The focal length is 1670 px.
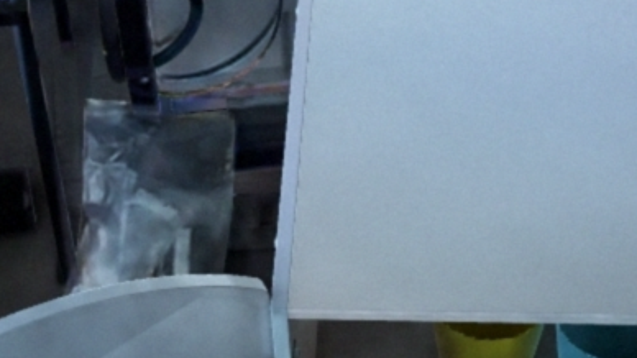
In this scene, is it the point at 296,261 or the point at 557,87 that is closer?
the point at 296,261

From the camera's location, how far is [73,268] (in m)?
2.86

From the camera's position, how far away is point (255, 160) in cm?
291.2

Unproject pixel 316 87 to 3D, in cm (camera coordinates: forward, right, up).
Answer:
(99.5, -0.1, 5.4)

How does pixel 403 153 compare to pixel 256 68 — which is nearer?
pixel 403 153

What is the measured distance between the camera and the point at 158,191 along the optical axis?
2845mm

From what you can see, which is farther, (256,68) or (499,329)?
(256,68)

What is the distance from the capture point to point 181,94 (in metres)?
2.78

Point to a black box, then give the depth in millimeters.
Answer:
(28, 211), 2978 millimeters

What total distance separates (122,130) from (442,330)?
1.79 meters

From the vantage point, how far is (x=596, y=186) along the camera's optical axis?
0.93 meters

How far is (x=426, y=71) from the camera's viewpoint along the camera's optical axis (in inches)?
39.43

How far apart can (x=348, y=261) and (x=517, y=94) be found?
0.533ft

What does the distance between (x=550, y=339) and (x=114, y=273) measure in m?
1.82

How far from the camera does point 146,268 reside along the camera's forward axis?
289.0cm

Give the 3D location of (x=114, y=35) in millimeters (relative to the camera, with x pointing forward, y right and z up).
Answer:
(2800, -339, 239)

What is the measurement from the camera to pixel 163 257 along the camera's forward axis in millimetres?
2879

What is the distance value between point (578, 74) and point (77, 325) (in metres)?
0.35
